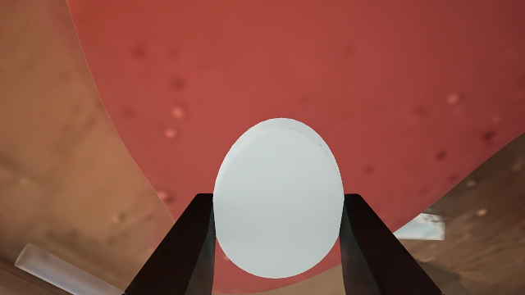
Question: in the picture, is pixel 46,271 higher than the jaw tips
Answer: No.

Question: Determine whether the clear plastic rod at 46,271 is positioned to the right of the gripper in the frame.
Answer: No.

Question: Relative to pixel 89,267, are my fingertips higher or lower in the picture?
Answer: Higher.

